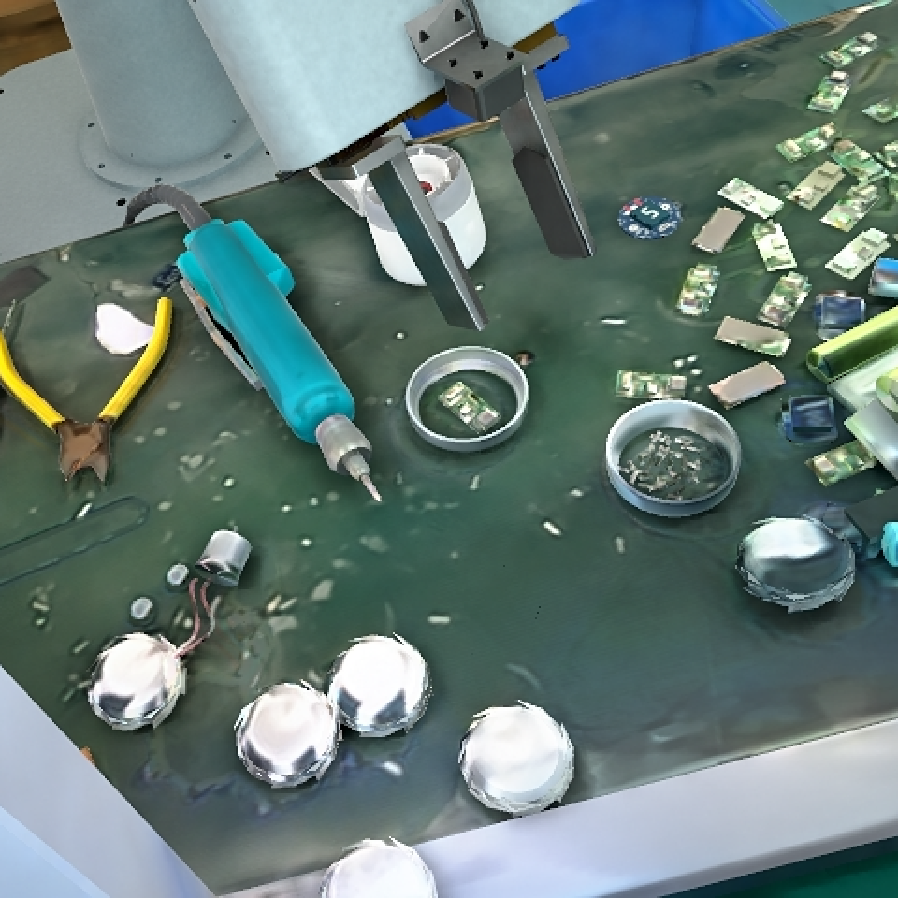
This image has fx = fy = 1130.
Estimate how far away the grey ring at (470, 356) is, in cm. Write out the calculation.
Real size ≈ 5.9 cm
Opposite edges: (406, 399), (527, 399)
Size in pixels = 527 − 406 = 121 px
Distance from the camera = focal length × real size / size in pixels = 1130 × 5.9 / 121 = 55.1 cm
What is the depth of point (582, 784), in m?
0.441
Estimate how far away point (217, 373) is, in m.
0.608
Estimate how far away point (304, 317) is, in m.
0.619
